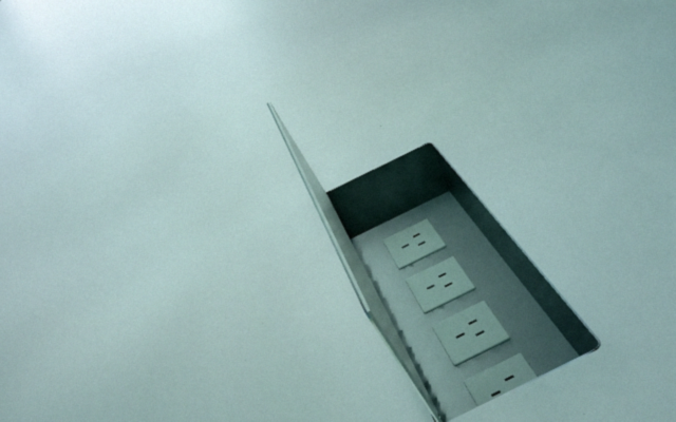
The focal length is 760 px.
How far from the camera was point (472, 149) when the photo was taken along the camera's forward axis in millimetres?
675

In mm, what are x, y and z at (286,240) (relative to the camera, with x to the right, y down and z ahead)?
(-45, 26, 673)

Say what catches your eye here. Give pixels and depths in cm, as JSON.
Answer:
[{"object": "rectangular panel", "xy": [332, 232], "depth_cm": 47.2}]

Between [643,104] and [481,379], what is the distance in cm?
27.2

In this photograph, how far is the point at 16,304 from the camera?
0.757 metres

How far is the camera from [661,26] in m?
0.715

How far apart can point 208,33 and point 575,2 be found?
1.885 ft

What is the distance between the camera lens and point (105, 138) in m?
0.997

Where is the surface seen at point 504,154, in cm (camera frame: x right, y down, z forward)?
(14.3, -4.9, 65.2)

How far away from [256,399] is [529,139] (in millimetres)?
319

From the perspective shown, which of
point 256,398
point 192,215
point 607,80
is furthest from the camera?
point 192,215

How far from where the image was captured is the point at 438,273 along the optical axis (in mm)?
656

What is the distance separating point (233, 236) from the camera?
0.707 meters

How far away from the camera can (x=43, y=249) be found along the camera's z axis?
82.4 cm

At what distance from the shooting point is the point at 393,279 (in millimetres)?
677

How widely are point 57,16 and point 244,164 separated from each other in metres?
0.986

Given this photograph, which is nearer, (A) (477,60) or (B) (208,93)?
(A) (477,60)

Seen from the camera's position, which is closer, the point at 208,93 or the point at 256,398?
the point at 256,398
